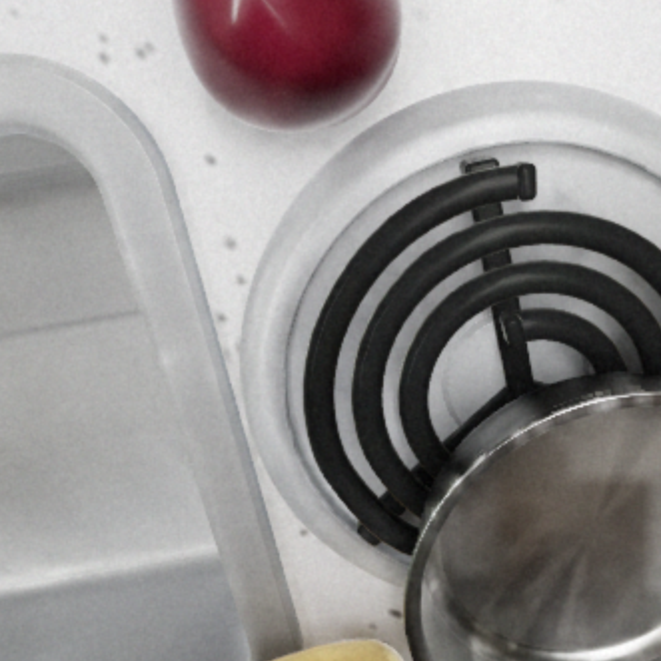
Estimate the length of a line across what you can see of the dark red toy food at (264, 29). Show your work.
True size ≈ 3.8 cm
Edges: (177, 29), (400, 29)
Size in pixels = 400 - 177 = 223 px
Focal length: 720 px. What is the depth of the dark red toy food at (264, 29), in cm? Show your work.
Depth = focal length · true size / size in pixels = 720 · 3.8 / 223 = 12.3 cm
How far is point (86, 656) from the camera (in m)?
0.236
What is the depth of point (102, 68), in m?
0.146
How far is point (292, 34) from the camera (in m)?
0.112
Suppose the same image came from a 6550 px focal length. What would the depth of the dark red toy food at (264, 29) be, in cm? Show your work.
Depth = focal length · true size / size in pixels = 6550 · 3.8 / 223 = 111.6 cm
